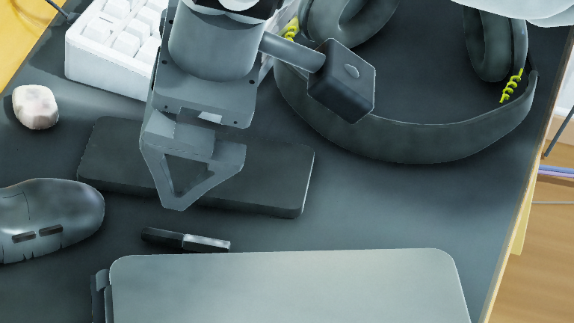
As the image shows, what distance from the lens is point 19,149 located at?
4.571 ft

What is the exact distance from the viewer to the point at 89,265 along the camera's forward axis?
130.0cm

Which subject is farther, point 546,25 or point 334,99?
point 334,99

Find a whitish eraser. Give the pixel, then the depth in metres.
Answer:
(36, 99), 1.418 metres

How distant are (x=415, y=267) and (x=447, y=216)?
4.29 inches

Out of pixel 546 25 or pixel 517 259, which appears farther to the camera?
pixel 517 259

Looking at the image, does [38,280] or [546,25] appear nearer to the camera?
[546,25]

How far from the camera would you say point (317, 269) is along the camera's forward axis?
1.261 metres

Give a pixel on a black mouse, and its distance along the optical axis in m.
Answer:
(23, 232), 1.286 m

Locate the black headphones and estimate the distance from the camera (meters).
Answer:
[505, 39], 1.452 meters

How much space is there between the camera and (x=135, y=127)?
1.407 m

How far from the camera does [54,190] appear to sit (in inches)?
51.59

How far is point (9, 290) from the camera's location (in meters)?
1.275

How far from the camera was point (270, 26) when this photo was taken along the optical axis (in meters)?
1.496

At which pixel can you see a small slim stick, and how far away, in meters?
(162, 238), 1.315 meters

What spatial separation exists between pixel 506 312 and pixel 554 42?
2.945ft

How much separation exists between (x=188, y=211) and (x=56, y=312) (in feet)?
0.454

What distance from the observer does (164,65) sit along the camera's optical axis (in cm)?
122.4

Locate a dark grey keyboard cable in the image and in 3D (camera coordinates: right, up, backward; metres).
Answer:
[71,17], at (-0.167, 0.112, -1.495)

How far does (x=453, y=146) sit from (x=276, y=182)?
0.136 m

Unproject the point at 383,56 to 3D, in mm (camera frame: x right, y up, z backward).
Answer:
(76, 83, -1519)

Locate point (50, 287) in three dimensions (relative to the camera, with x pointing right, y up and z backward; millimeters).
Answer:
(-157, -84, -1280)
